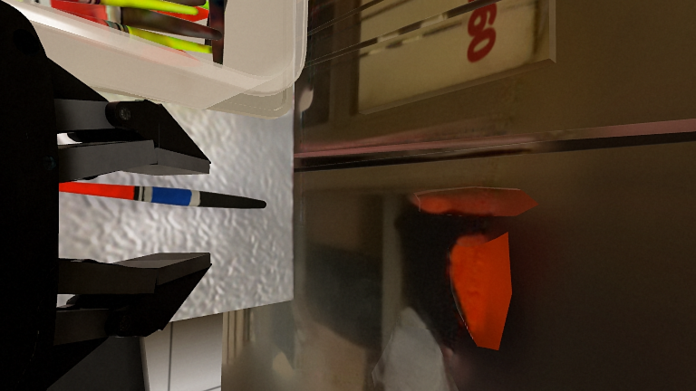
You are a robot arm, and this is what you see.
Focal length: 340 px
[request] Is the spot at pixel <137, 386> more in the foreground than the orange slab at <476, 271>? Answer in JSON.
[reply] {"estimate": false}
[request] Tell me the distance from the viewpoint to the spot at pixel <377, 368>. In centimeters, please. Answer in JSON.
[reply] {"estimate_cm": 43.6}
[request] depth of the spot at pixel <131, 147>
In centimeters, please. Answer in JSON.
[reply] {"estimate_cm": 10.7}
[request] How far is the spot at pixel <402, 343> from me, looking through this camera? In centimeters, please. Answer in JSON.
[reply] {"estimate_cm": 41.0}
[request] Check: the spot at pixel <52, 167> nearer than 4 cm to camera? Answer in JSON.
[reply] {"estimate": false}
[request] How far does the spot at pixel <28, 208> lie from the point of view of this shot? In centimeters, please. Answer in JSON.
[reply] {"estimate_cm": 6.3}
